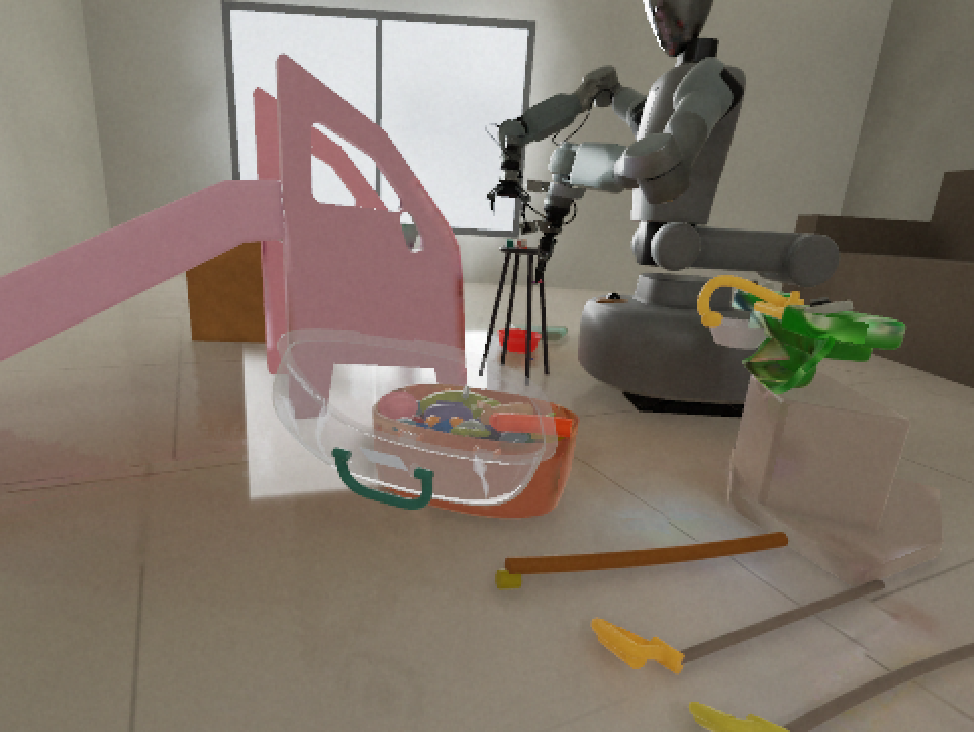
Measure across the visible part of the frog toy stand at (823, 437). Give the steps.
True size ≈ 44.9 cm
Opposite edges: (802, 299), (847, 584)
Size in the image = √((847 - 802)² + (584 - 299)²) = 289 px
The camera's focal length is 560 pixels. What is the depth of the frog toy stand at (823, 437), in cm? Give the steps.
Distance from the camera = focal length × true size / size in the image = 560 × 44.9 / 289 = 87.0 cm
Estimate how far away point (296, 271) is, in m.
1.221
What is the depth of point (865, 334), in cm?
84.7
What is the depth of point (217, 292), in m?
1.957
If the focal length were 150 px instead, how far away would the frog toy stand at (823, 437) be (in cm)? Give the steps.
Distance from the camera = focal length × true size / size in the image = 150 × 44.9 / 289 = 23.3 cm
